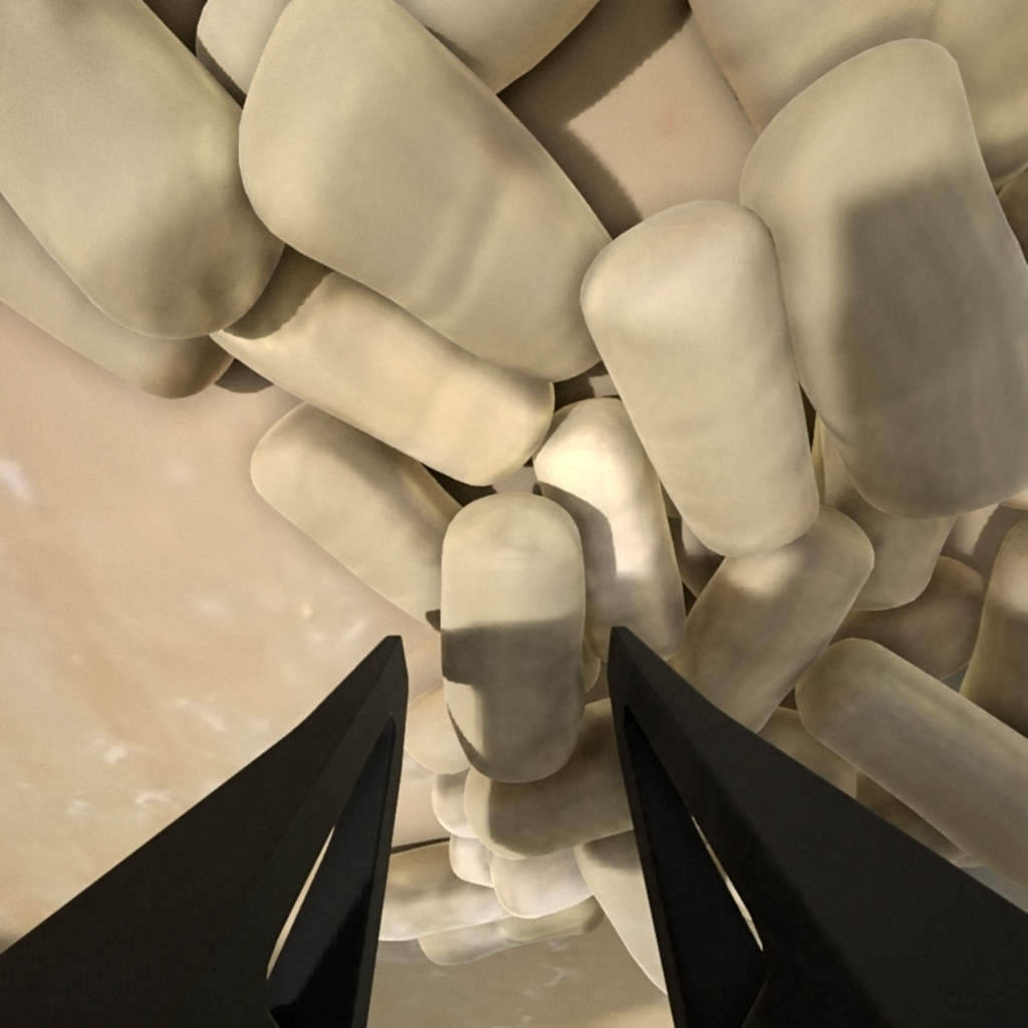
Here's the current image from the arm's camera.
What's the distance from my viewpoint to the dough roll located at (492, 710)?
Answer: 10.1 centimetres
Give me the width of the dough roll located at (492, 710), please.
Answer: 2.6 centimetres
